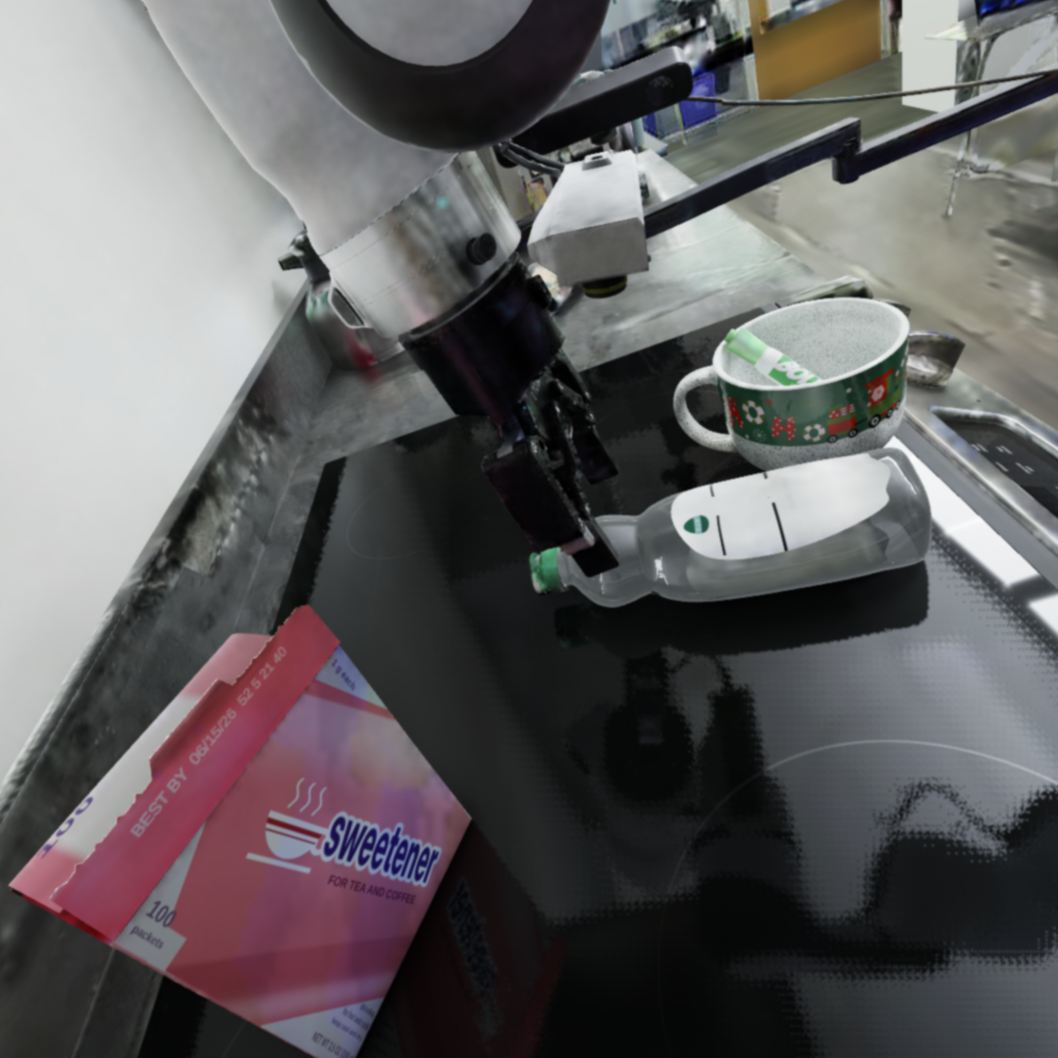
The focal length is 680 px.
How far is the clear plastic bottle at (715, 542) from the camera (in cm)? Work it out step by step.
True size ≈ 21.5 cm
Edges: (559, 574), (929, 500)
Apparent size = √((929 − 559)² + (574 − 500)²) = 377 px
Distance from the camera = focal length × true size ÷ apparent size = 680 × 21.5 ÷ 377 = 38.8 cm
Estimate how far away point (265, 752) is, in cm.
25.5
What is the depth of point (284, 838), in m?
0.264
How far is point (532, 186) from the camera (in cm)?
111.2
